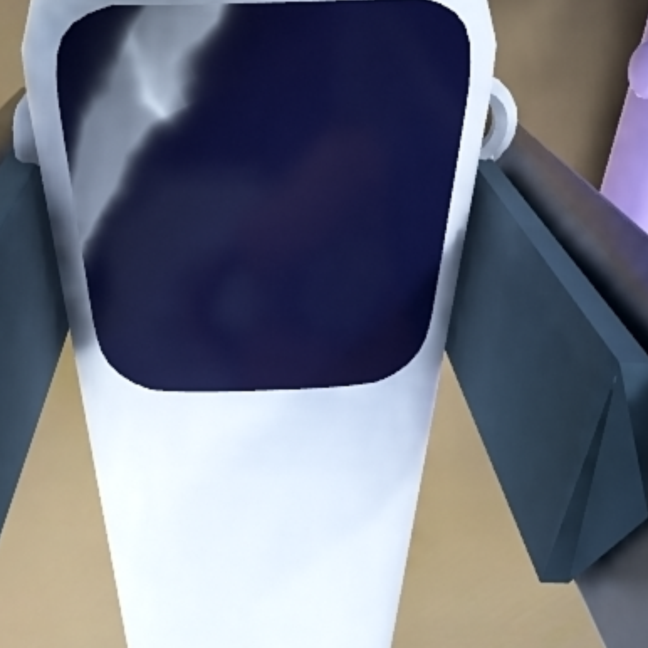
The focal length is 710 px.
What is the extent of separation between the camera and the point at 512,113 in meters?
0.064

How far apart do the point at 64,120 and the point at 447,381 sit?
132 mm

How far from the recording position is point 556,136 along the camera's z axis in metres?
0.140

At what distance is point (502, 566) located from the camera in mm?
203

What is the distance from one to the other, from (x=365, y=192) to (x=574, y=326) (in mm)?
17

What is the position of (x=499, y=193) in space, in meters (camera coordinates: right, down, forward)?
(0.015, -0.011, 0.061)

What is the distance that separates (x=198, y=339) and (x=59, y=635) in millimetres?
176

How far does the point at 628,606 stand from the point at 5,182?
5.3cm

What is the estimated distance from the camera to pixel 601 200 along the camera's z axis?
5.8 centimetres

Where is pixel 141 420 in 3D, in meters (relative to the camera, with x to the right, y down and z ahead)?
(-0.018, 0.009, 0.068)

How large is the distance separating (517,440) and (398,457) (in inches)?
0.79

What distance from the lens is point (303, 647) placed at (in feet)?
0.315

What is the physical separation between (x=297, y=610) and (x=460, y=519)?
110mm

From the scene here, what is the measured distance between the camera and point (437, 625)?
0.214 meters

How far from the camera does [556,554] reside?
54 mm

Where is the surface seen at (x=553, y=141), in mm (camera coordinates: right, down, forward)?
(44, -36, 140)

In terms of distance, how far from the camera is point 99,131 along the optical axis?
48 millimetres

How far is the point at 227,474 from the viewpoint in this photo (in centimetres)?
7.3
